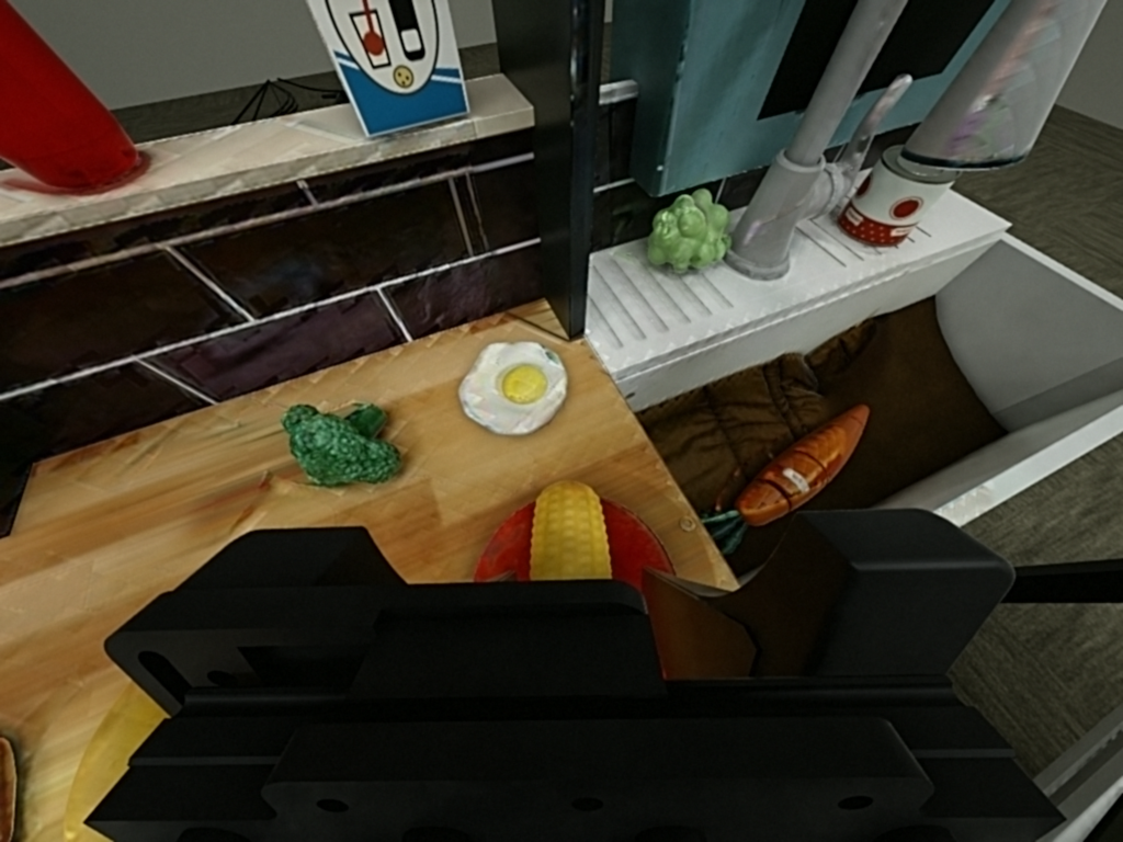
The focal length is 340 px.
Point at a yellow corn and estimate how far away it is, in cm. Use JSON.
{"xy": [556, 520], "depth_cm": 14.7}
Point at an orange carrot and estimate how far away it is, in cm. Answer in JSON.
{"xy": [771, 493], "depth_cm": 27.4}
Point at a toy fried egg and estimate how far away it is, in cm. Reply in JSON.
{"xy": [505, 399], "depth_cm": 21.2}
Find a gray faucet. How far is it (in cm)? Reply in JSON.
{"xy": [774, 195], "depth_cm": 22.9}
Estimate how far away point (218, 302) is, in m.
0.17
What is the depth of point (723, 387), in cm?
31.1
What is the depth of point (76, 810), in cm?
11.1
